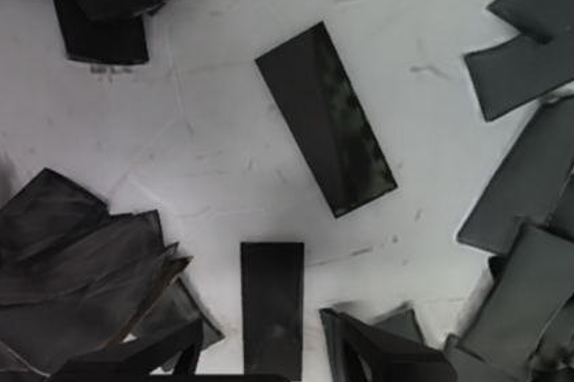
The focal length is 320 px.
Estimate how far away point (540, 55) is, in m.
0.193
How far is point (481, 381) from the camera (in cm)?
24.6
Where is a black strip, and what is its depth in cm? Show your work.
Position in the image: (282, 308)
Edges: (242, 312), (302, 312)
Size in pixels = 302 - 242 = 60 px
Physical size ≈ 4.5 cm
Distance = focal length · physical size / size in pixels = 320 · 4.5 / 60 = 24.0 cm
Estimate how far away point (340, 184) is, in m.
0.218
